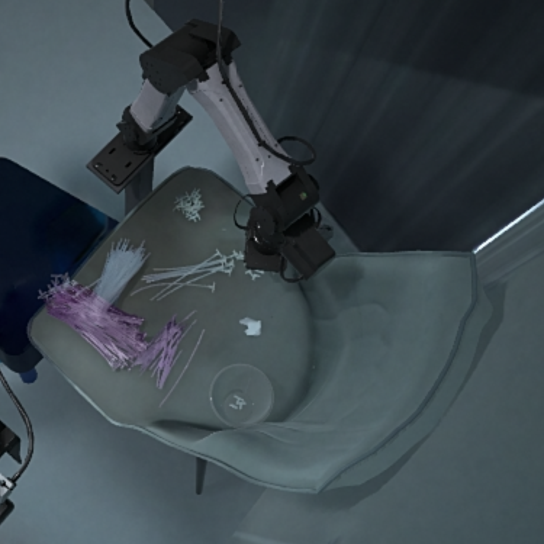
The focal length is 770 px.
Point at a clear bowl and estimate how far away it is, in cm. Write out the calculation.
Location: (248, 374)
Opposite edges: (231, 365), (251, 426)
Apparent size = sqrt((251 - 231)^2 + (426 - 365)^2) = 64 px
Actual size: about 11.1 cm
Distance from the camera = focal length * actual size / apparent size = 770 * 11.1 / 64 = 133.5 cm
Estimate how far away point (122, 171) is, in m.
1.417
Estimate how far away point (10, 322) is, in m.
1.449
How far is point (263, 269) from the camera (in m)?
1.228
